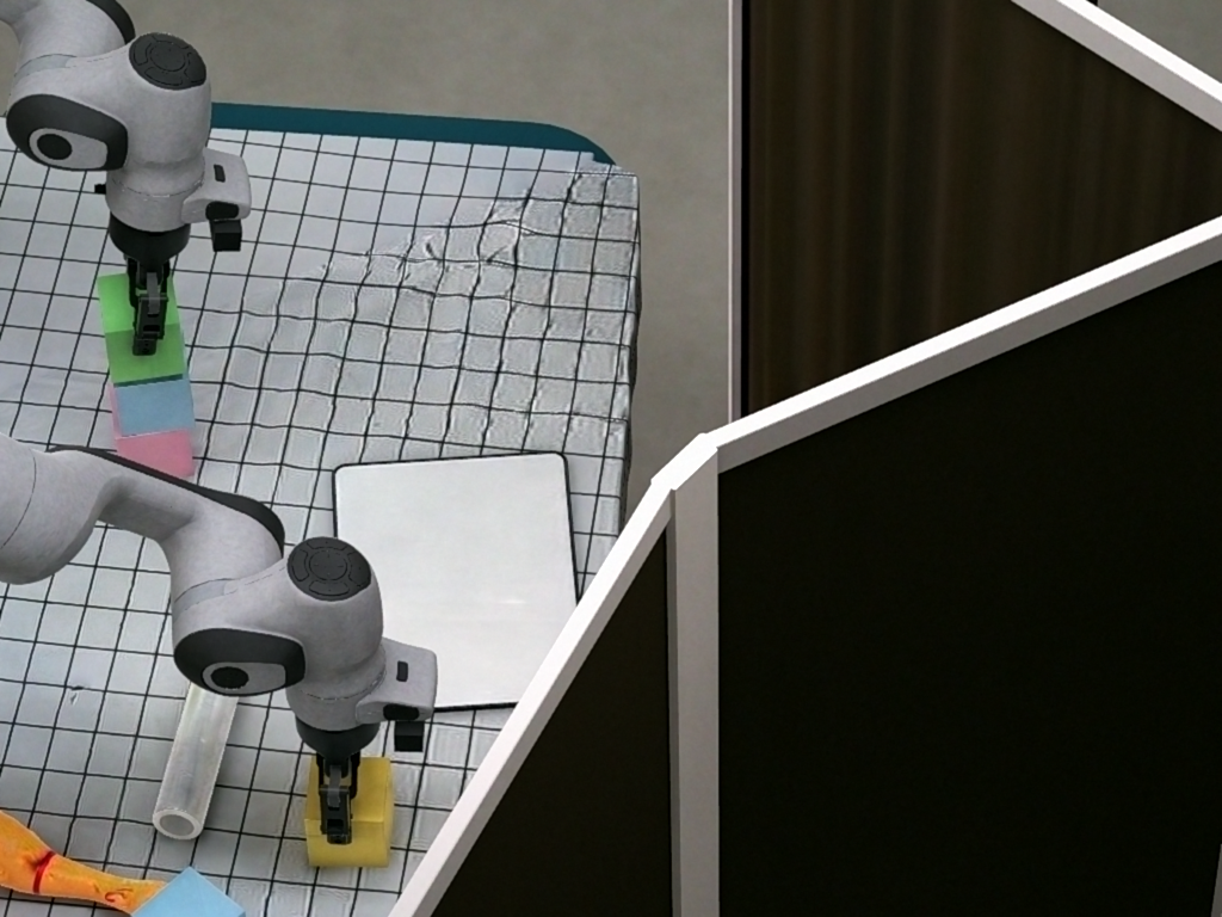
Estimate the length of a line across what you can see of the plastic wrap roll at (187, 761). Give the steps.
Real size ≈ 4.6 cm
Edge pixels: (169, 756), (218, 770)
Size in the image = sqrt((218 - 169)^2 + (770 - 756)^2) = 51 px
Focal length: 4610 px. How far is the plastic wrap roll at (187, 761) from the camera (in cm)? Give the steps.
Distance = focal length * real size / size in the image = 4610 * 4.6 / 51 = 415.8 cm
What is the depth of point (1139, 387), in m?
3.320
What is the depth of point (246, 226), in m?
4.651
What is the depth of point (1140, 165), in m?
3.442
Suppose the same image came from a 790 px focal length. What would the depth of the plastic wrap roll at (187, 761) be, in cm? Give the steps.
Distance = focal length * real size / size in the image = 790 * 4.6 / 51 = 71.3 cm
